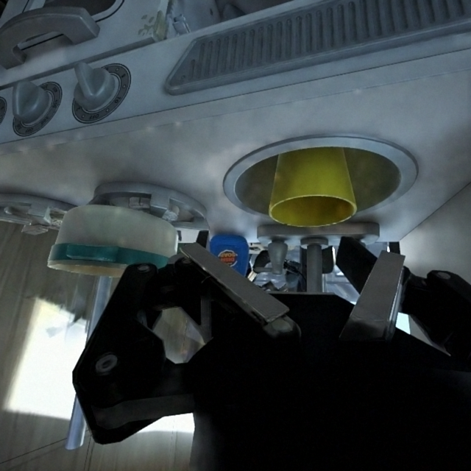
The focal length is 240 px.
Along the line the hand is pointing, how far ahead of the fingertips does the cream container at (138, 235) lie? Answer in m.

0.052 metres

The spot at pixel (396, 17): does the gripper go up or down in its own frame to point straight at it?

up

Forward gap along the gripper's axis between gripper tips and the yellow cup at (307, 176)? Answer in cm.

4.3 centimetres

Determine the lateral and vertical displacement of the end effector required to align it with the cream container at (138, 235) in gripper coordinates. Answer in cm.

left 11.6 centimetres and down 2.1 centimetres

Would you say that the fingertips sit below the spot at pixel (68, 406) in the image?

no

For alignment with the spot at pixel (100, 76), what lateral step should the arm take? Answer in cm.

left 13.0 centimetres

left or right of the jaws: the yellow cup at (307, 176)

right

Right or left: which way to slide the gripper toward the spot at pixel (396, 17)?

right

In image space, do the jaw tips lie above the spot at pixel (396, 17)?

no

